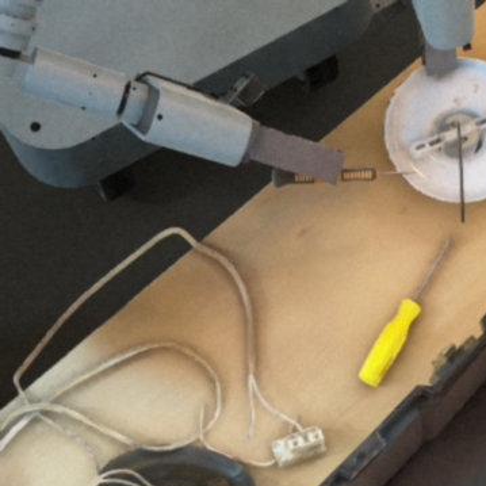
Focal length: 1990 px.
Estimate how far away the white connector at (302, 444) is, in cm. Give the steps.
True size ~ 4.9 cm
Endpoints: (275, 455), (323, 437)
Size in pixels = sqrt((323 - 275)**2 + (455 - 437)**2) = 51 px
Distance from the camera = focal length * true size / size in pixels = 1990 * 4.9 / 51 = 191.2 cm
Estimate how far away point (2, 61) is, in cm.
166.4
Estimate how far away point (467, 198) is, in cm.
184.4
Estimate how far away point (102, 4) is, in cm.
235.8
